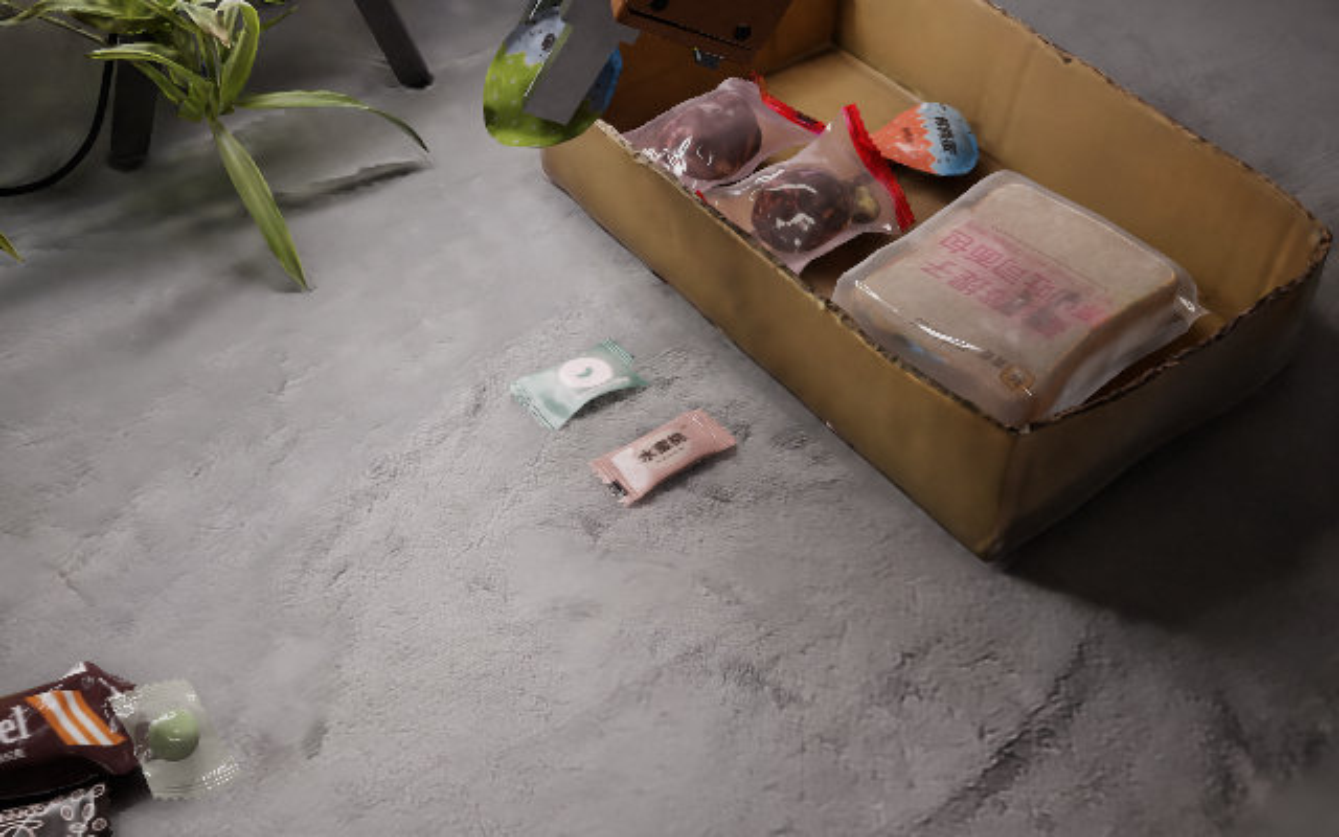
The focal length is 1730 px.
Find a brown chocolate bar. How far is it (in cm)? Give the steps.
Location: (63, 725)
Opposite edges: (59, 680), (74, 784)
Apparent size = √((74 - 59)² + (784 - 680)²) = 105 px
Actual size ≈ 3.1 cm
Depth = focal length × actual size / apparent size = 1730 × 3.1 / 105 = 51.1 cm
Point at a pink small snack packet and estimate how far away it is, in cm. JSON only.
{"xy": [657, 459], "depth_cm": 60.1}
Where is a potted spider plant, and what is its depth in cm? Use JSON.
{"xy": [224, 68], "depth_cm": 63.9}
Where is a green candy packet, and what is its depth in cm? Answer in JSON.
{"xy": [563, 383], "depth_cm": 62.5}
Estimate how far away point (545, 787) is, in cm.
51.6
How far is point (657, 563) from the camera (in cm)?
57.6
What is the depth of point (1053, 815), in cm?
51.6
